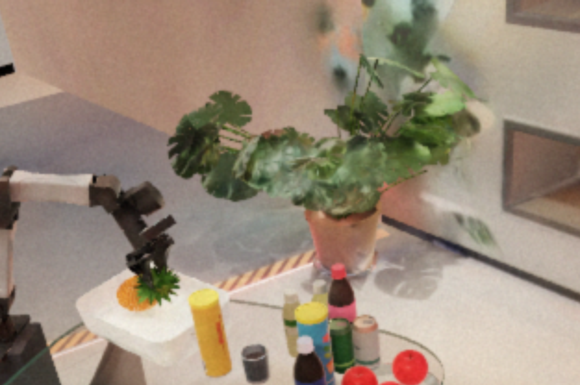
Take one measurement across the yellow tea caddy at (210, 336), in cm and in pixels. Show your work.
Actual size ≈ 20.9 cm
Edge pixels: (201, 289), (218, 377)
Size in the image = sqrt((218 - 201)^2 + (377 - 289)^2) = 90 px
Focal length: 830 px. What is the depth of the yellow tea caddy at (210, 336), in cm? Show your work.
Distance from the camera = focal length * actual size / size in the image = 830 * 20.9 / 90 = 192.7 cm
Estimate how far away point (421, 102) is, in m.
2.517
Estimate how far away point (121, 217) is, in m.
1.946
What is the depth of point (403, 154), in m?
2.708
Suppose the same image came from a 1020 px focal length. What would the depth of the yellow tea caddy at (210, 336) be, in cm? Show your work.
Distance from the camera = focal length * actual size / size in the image = 1020 * 20.9 / 90 = 236.9 cm
